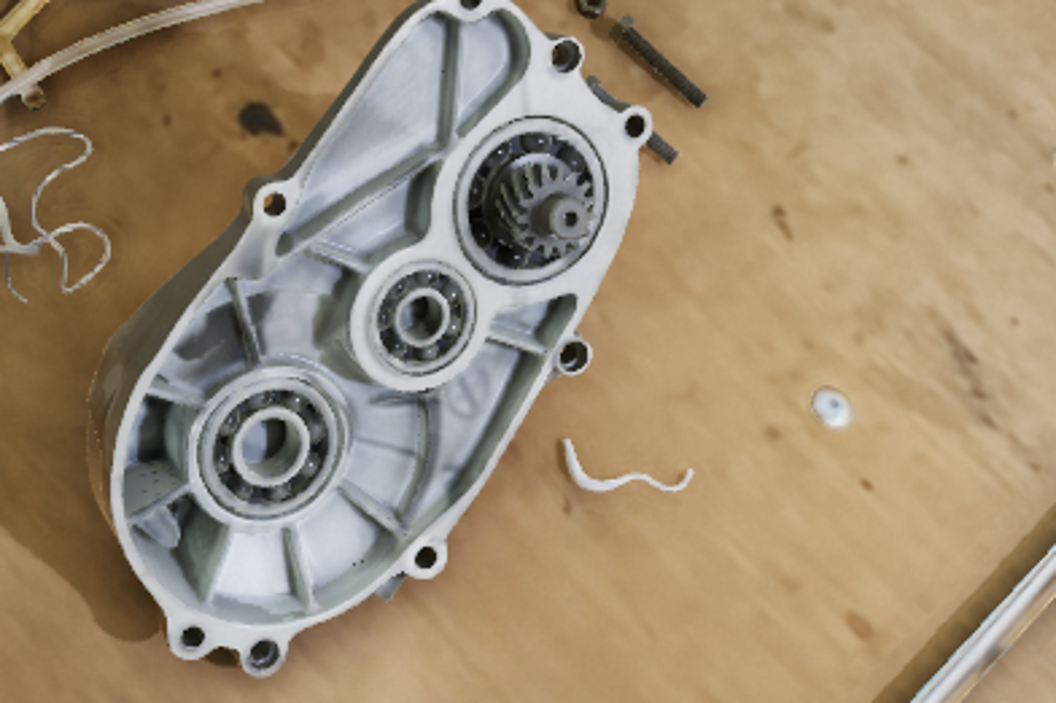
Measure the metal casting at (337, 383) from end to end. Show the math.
Physical size ≈ 18.2 cm
Endpoints: (151, 595), (592, 93)
Size in the image = sqrt((592 - 151)^2 + (595 - 93)^2) = 668 px
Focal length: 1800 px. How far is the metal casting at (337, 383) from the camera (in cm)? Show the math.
Depth = focal length * physical size / size in the image = 1800 * 18.2 / 668 = 49.0 cm
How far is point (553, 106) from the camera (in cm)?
49.8
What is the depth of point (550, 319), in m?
0.518
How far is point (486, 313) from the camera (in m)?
0.500
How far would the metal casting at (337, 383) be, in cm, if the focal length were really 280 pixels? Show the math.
Depth = focal length * physical size / size in the image = 280 * 18.2 / 668 = 7.6 cm
